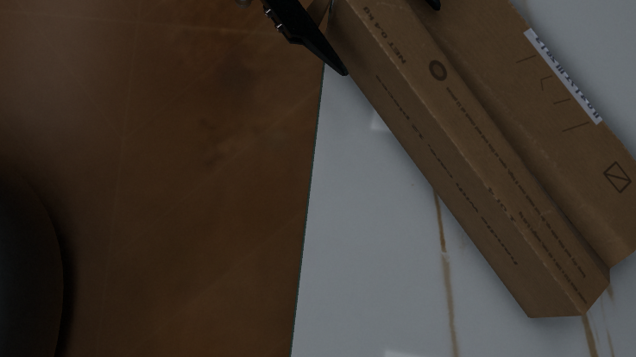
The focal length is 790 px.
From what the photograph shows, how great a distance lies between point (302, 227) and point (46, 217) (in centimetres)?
39.3

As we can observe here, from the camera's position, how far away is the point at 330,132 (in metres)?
0.489

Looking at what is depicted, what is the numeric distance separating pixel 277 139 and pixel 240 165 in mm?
74

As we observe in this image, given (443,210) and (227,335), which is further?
(227,335)

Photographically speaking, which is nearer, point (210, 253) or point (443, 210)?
point (443, 210)

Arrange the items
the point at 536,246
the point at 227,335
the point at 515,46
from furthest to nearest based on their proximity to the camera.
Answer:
the point at 227,335
the point at 515,46
the point at 536,246

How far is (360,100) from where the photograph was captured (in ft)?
1.601

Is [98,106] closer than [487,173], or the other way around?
[487,173]

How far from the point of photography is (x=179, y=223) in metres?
1.273

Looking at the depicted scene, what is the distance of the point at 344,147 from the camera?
48.8cm

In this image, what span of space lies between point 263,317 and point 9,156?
50.4cm

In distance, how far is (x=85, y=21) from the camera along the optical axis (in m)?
1.311

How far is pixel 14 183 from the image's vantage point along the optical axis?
1.164 meters

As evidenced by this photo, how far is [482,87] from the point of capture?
0.441m

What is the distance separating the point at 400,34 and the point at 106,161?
96.1 cm

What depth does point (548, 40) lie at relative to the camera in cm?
47.7

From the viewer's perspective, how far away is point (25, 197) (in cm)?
116.5

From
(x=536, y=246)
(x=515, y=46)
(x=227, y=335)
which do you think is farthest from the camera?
(x=227, y=335)

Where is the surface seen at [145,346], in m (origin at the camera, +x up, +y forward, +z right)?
(-0.270, 1.268, -0.277)

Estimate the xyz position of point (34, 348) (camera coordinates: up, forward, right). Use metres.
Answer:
(-0.240, 1.113, -0.400)

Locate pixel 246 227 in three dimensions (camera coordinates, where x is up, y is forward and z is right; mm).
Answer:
(-78, 1260, -114)

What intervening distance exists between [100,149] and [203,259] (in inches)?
9.82

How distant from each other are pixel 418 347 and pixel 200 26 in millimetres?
920
